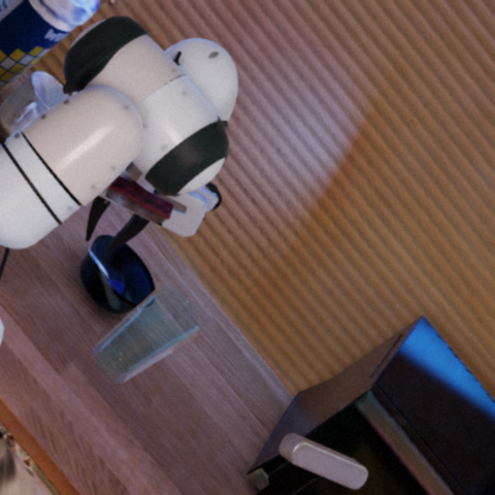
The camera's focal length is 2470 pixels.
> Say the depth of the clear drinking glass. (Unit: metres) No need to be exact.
~3.3 metres
